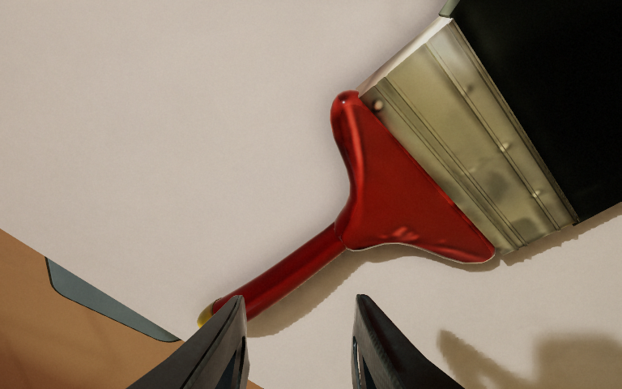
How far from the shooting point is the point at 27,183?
141 millimetres

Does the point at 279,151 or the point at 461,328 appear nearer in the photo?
the point at 279,151

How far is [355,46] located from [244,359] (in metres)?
0.106

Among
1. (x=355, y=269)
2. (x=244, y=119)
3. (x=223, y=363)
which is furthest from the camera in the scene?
(x=355, y=269)

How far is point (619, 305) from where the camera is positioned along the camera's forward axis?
0.150 metres

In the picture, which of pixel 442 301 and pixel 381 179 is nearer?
pixel 381 179

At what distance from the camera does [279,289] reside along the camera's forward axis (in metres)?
0.141

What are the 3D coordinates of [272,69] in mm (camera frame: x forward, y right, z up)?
(106, -14, 45)

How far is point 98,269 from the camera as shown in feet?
0.551

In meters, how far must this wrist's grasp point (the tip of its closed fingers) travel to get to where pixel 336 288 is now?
0.068

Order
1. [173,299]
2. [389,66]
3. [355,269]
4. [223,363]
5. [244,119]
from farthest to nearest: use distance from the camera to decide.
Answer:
[173,299]
[355,269]
[244,119]
[389,66]
[223,363]

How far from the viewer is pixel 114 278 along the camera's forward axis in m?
0.171

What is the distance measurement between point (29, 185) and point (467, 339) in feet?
0.806

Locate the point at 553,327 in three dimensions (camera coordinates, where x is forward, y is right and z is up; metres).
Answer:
(0.162, 0.133, -0.073)

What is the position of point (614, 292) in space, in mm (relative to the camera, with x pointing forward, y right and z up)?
(146, 150, -48)

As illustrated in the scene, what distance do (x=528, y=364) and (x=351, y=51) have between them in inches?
8.22

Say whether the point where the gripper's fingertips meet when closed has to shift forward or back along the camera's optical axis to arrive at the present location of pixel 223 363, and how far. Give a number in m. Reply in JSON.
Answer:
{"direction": "back", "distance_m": 0.026}

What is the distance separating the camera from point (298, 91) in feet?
0.359

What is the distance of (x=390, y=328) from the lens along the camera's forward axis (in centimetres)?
7.4

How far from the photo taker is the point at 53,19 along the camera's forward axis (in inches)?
4.09

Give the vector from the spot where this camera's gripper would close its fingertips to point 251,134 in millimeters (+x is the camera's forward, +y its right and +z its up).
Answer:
(24, -20, 63)

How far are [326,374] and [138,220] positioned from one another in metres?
0.158

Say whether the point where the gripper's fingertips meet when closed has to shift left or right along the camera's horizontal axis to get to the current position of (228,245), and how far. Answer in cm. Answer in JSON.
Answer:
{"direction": "left", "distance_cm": 3.8}

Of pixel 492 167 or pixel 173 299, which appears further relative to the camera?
pixel 173 299

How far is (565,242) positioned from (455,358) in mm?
97

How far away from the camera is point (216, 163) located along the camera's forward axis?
0.127 m

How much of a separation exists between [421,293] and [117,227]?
0.162 metres
